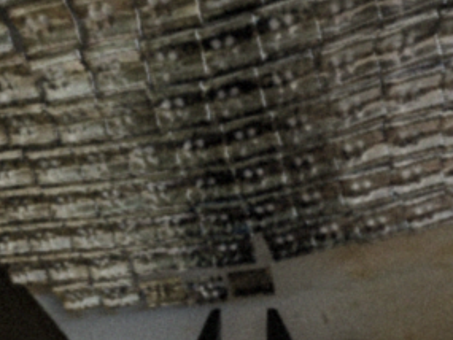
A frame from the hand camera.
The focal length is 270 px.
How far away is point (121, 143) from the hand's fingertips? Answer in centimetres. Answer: 7.8
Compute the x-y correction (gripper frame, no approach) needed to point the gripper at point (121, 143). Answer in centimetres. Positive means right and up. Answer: [-4.2, +6.4]
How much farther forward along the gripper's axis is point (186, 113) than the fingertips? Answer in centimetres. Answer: 1.5
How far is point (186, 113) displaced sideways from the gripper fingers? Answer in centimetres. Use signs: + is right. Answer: -1.9
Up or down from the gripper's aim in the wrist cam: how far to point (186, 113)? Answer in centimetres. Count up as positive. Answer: +7.4
